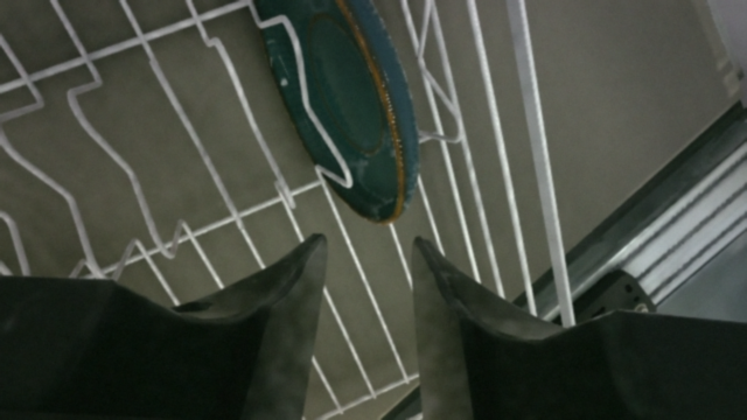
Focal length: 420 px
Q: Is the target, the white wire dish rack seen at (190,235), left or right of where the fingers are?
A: left
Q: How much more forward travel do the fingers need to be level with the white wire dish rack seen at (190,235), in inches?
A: 2.3in
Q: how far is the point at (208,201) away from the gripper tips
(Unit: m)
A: 0.176m
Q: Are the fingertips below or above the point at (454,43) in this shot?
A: below
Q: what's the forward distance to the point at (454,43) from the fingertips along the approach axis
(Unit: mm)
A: 180mm
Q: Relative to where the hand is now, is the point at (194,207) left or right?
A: left
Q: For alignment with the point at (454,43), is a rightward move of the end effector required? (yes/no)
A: yes
